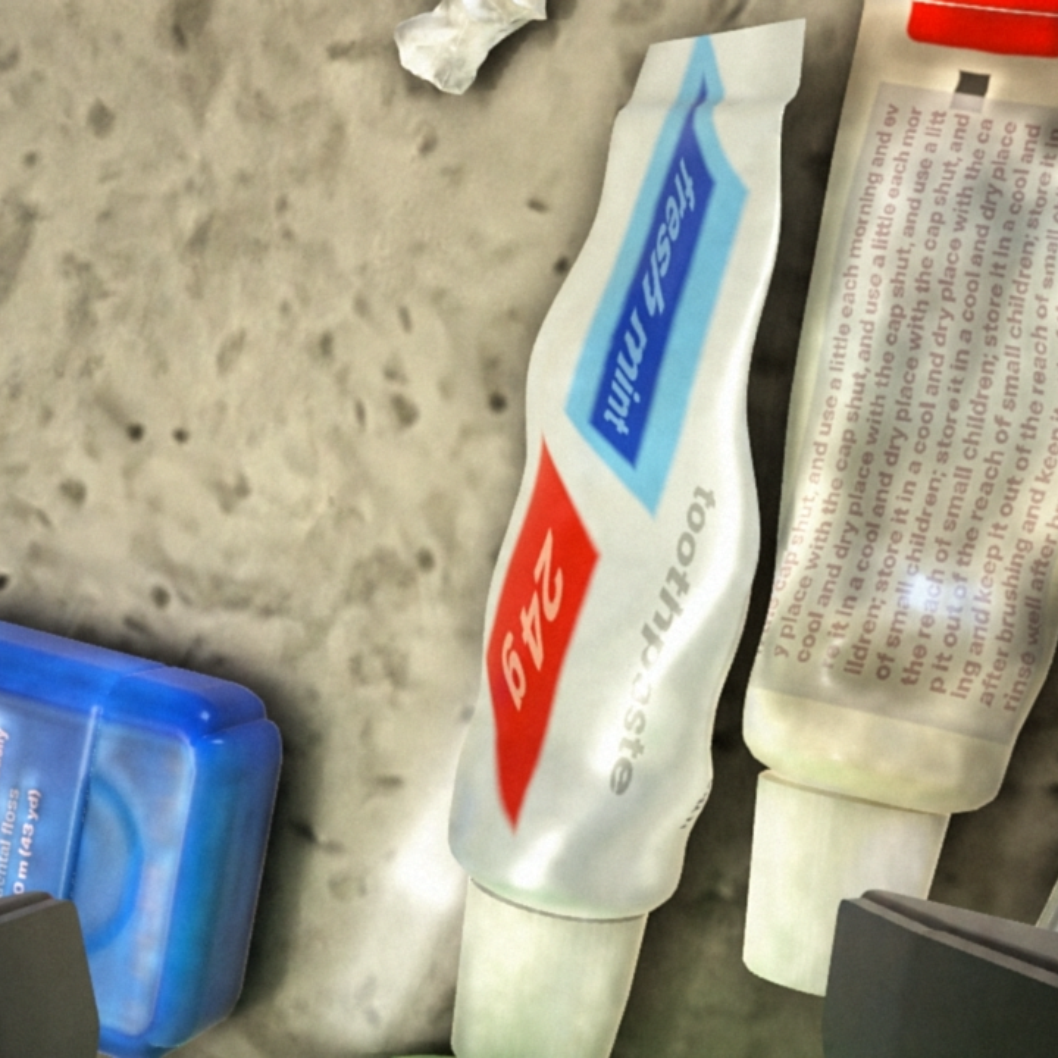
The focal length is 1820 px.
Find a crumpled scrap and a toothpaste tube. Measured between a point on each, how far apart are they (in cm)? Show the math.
Crumpled scrap: pixel (454, 44), depth ≈ 18.6 cm
Toothpaste tube: pixel (637, 384), depth ≈ 16.5 cm
Gap in the image plane ≈ 4.0 cm
Depth gap = 18.6 − 16.5 = 2.1 cm
Total distance = √(gap in the image plane² + depth gap²) = √(4.0² + 2.1²) = 4.5 cm
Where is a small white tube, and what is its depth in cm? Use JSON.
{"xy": [911, 531], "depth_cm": 16.2}
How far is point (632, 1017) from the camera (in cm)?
19.0
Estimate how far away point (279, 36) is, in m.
0.200
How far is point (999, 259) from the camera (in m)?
0.165
